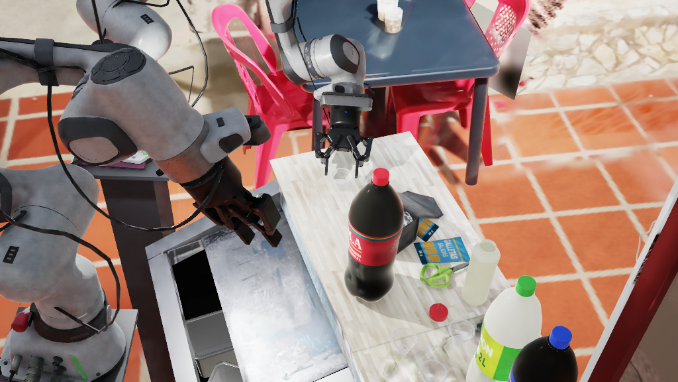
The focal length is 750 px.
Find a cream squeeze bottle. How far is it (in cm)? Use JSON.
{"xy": [488, 254], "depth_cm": 146.0}
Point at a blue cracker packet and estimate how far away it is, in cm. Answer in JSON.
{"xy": [453, 253], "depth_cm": 165.2}
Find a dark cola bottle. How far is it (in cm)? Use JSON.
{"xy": [367, 242], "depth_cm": 140.3}
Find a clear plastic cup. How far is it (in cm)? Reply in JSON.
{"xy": [402, 345], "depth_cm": 148.2}
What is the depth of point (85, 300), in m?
1.26
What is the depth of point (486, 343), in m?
1.26
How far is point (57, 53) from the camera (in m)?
1.02
